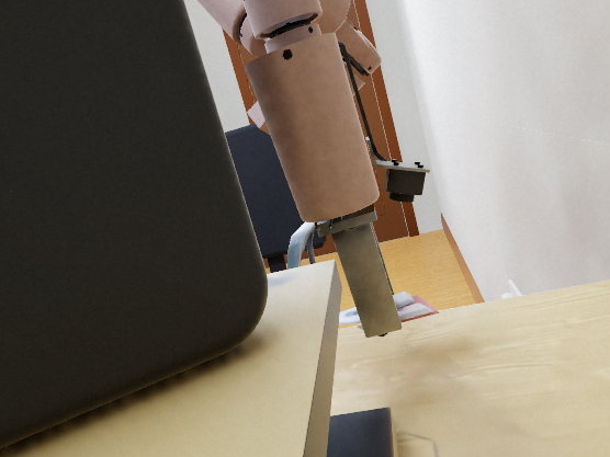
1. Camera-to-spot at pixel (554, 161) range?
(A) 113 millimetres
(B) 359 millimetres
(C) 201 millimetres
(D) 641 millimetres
D
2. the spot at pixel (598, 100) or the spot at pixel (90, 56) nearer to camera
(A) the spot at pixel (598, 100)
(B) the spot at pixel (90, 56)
B
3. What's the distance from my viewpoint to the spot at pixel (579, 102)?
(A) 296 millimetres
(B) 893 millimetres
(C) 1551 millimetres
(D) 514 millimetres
D
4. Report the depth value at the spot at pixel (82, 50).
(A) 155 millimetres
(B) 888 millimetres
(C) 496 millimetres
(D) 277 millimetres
A
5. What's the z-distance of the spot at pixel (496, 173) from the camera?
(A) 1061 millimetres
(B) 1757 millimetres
A
